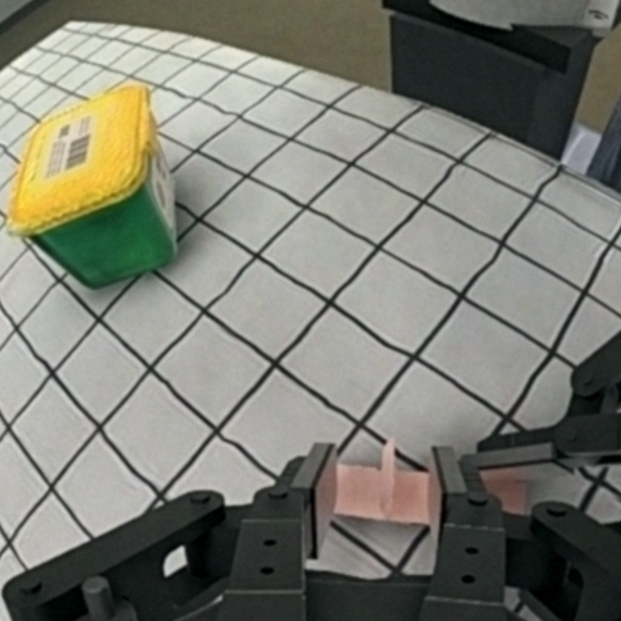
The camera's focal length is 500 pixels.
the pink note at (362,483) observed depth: 18 centimetres.
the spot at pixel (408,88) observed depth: 42 centimetres.
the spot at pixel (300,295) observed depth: 23 centimetres.
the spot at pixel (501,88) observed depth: 35 centimetres.
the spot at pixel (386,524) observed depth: 18 centimetres.
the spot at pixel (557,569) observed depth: 9 centimetres.
